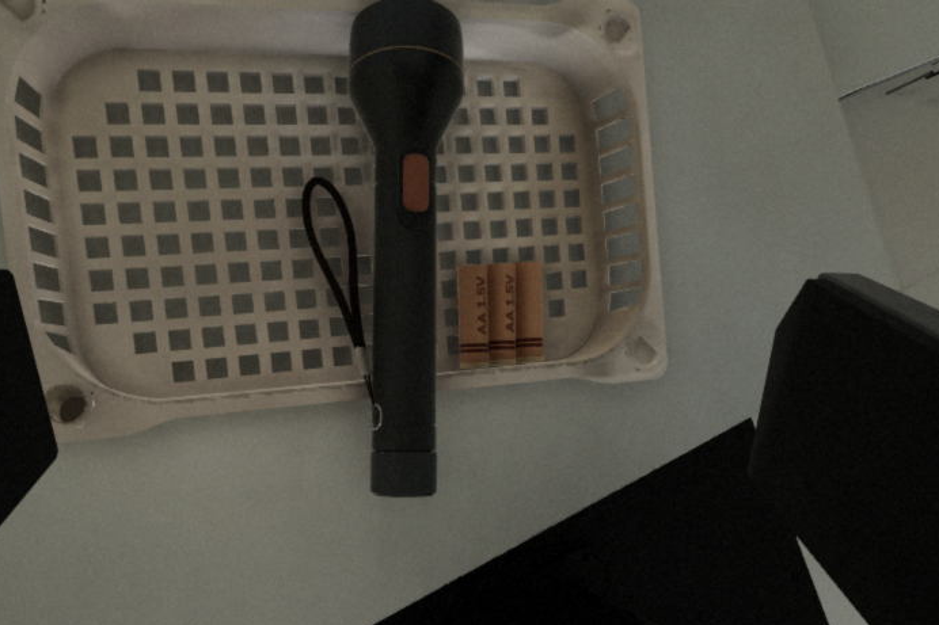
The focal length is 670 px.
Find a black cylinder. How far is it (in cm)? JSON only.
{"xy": [396, 475], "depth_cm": 26.3}
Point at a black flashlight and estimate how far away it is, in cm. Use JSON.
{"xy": [413, 46], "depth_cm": 26.6}
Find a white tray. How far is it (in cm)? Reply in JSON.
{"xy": [84, 39], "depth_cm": 27.0}
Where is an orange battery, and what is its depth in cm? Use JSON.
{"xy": [466, 286], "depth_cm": 31.8}
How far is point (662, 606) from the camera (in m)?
0.542
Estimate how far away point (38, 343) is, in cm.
25.0
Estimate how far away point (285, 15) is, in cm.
27.7
